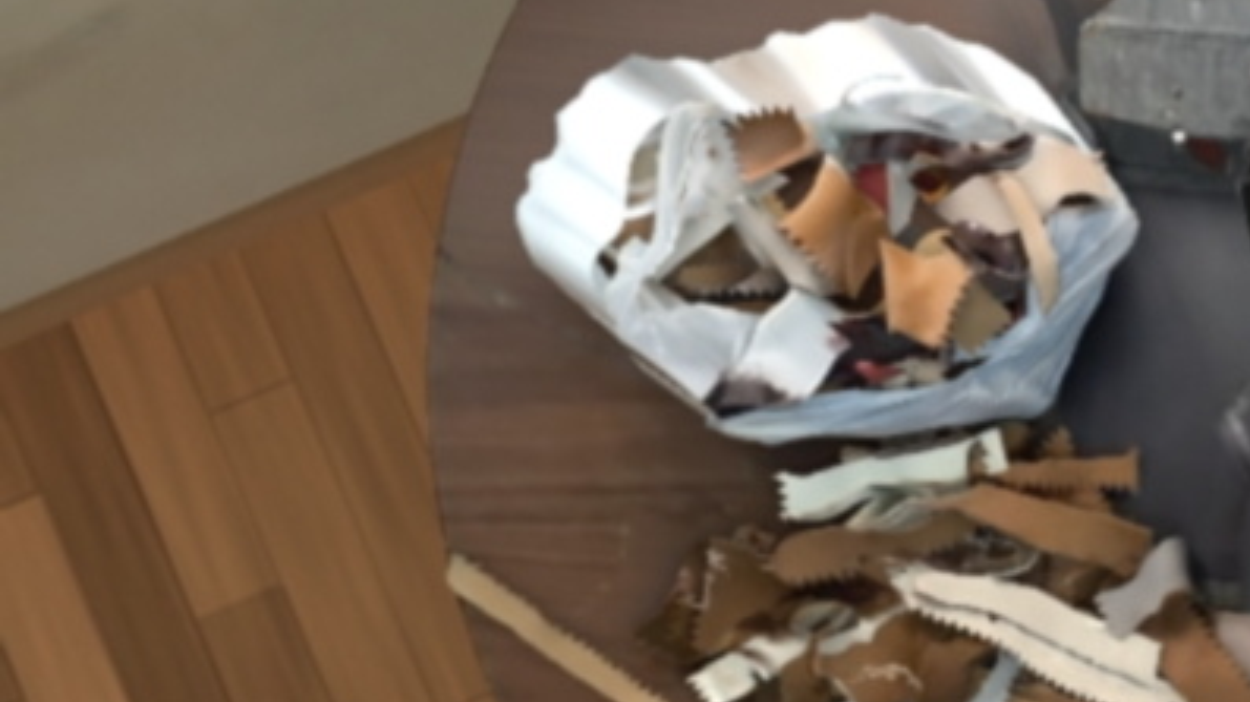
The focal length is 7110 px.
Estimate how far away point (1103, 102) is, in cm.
450.9
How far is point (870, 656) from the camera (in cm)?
443.1
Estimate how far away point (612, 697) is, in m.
4.488
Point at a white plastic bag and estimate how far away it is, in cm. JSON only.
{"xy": [914, 92], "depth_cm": 442.6}
